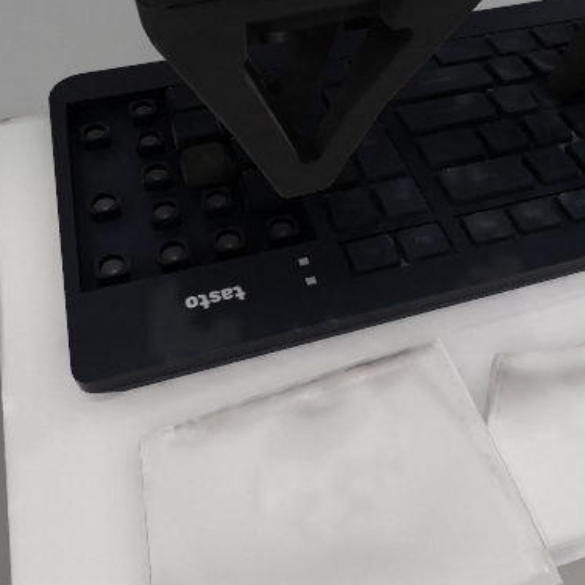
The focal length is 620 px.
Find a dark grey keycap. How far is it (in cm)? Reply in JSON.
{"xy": [202, 158], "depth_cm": 23.2}
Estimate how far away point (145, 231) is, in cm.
21.8
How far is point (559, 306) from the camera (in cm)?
21.0
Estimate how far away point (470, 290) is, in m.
0.200
